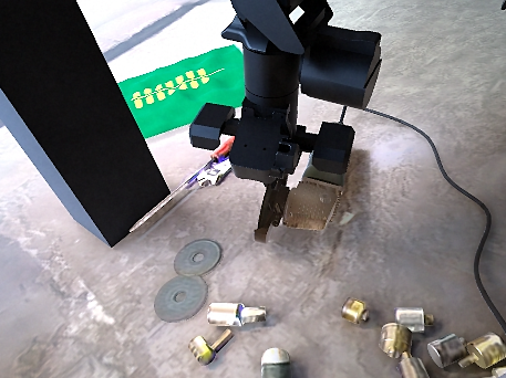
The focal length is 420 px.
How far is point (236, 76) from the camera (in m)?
1.05
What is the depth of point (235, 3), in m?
0.36
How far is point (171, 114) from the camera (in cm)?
99.8
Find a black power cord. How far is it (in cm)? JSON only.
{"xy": [487, 229], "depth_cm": 53.5}
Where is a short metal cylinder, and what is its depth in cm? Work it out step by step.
Location: (452, 347)
Opposite edges: (431, 357), (466, 340)
Span in pixels = √((466 - 431)² + (357 - 340)²) = 39 px
Real span ≈ 3.8 cm
Depth = focal length × real span / span in pixels = 420 × 3.8 / 39 = 40.9 cm
